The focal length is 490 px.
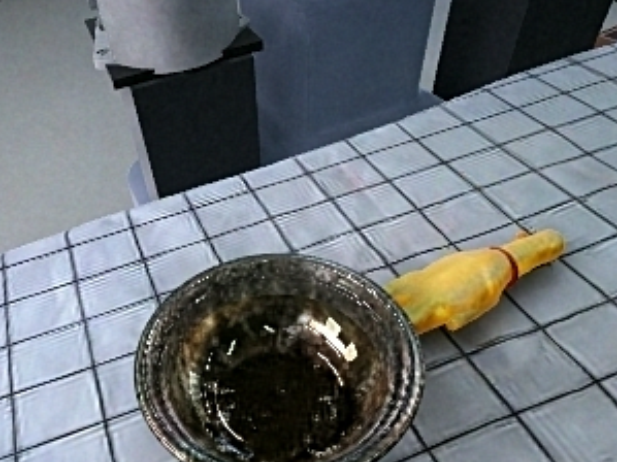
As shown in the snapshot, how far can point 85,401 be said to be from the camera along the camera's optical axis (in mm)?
242

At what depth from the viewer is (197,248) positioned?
33.8 centimetres

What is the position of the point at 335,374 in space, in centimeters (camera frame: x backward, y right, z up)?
(-25.8, 1.2, -7.8)

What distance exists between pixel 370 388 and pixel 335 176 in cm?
19.9

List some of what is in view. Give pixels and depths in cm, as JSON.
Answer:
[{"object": "yellow rubber chicken toy", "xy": [442, 285], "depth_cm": 27.4}, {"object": "bowl", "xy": [277, 376], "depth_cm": 25.8}]

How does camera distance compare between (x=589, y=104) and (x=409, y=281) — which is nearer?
(x=409, y=281)

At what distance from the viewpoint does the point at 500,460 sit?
230mm

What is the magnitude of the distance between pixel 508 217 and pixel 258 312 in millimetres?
189

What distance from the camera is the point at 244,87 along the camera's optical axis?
0.593 m

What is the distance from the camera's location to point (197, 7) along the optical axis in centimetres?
53.2

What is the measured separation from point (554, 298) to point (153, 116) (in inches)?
17.04

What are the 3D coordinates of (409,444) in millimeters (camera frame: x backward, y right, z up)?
(-233, 47, -103)

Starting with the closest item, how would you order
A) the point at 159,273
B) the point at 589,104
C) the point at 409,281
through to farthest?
the point at 409,281
the point at 159,273
the point at 589,104

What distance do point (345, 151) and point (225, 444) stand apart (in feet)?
0.888

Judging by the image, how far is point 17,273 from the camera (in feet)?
1.039

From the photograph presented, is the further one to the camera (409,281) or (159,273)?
(159,273)

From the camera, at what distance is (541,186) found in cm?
38.9

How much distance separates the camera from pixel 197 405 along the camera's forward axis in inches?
9.21
